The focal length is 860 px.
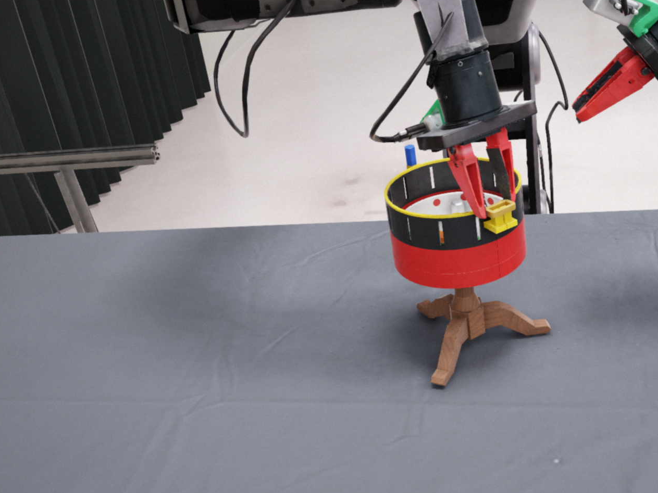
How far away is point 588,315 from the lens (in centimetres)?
101.8

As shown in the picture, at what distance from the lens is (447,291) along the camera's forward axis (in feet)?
3.654

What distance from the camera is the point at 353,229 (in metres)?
1.314

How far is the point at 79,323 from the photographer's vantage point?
1.188m

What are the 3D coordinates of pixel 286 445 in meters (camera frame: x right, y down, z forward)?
(-0.044, 0.207, 0.896)

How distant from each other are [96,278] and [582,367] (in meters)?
0.730

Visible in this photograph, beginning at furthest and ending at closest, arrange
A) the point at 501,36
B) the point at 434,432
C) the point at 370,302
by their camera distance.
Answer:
the point at 501,36 → the point at 370,302 → the point at 434,432

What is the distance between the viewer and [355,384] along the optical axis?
3.180ft

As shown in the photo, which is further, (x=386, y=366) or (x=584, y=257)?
(x=584, y=257)

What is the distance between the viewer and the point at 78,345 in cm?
113.7

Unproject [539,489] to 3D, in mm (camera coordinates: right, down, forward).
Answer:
(193, 222, 787)

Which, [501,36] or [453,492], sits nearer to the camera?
[453,492]

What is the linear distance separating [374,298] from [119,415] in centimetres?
35.5

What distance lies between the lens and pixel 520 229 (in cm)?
89.9

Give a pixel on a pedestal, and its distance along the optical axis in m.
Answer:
(463,312), 0.969 m

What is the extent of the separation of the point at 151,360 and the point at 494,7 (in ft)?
2.375

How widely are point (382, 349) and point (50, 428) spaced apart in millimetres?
393

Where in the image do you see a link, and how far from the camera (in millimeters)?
[512, 206], 840 millimeters

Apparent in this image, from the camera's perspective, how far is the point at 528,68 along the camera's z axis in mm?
1471
